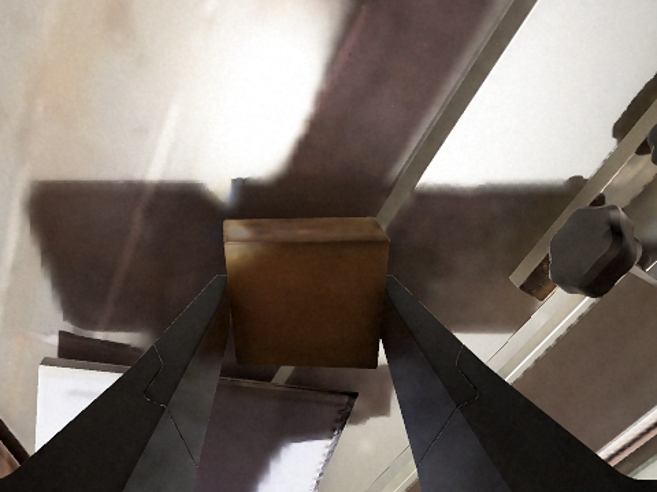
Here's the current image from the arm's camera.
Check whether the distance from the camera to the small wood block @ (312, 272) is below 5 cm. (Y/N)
N

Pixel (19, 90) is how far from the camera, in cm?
12.3 cm or so.

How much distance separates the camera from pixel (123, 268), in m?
The camera is 0.155 m from pixel (123, 268).

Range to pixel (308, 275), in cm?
Roughly 11.6 cm from the viewpoint.

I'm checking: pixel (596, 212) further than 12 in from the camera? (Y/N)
N

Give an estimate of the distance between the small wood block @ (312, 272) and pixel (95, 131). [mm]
I get 89 mm.

